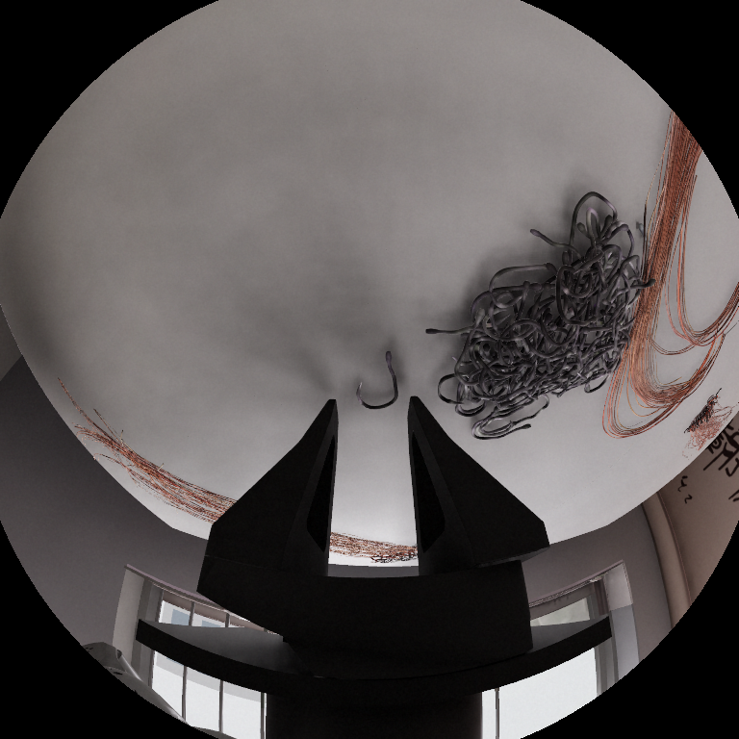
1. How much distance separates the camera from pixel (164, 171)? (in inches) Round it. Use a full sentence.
The estimated depth of pixel (164, 171) from the camera is 2in.
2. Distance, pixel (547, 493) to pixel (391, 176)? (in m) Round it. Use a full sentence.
Taking depth into account, pixel (547, 493) and pixel (391, 176) are 0.31m apart.
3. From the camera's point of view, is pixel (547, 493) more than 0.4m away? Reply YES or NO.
NO.
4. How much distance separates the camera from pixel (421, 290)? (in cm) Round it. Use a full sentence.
Pixel (421, 290) appears at a camera distance of 9cm.
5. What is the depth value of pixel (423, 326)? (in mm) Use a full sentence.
In camera coordinates, pixel (423, 326) has a depth of 103mm.
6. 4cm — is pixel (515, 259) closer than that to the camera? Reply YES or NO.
NO.
